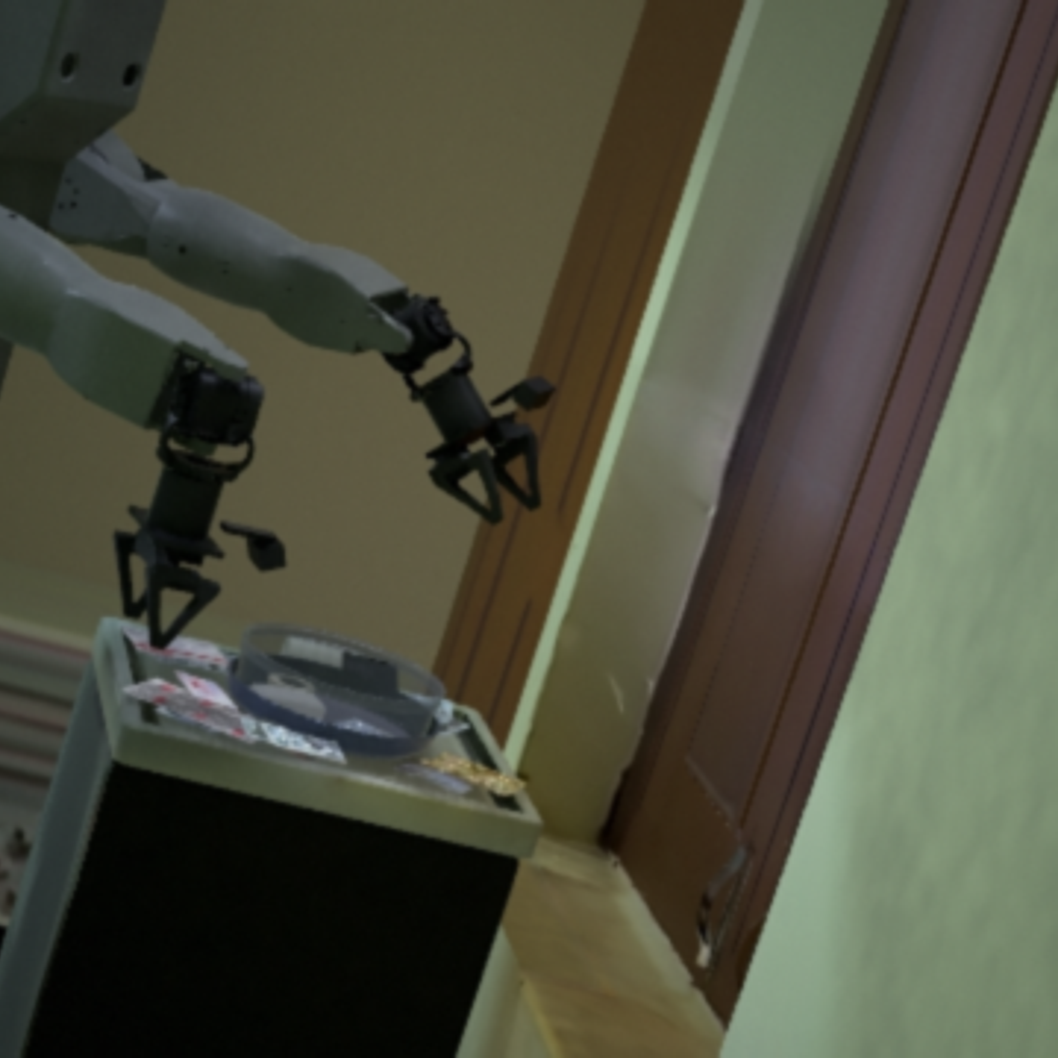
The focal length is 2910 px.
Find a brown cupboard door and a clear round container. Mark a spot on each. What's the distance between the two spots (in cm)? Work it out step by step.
Brown cupboard door: pixel (712, 827), depth ≈ 267.5 cm
Clear round container: pixel (354, 686), depth ≈ 270.4 cm
Gap in the image plane ≈ 35.5 cm
Depth gap = 270.4 − 267.5 = 2.9 cm
Straight-line distance = √(gap in the image plane² + depth gap²) = √(35.5² + 2.9²) = 35.6 cm
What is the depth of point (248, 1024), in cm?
251.2
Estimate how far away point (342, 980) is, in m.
2.520
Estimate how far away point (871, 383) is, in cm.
256.9
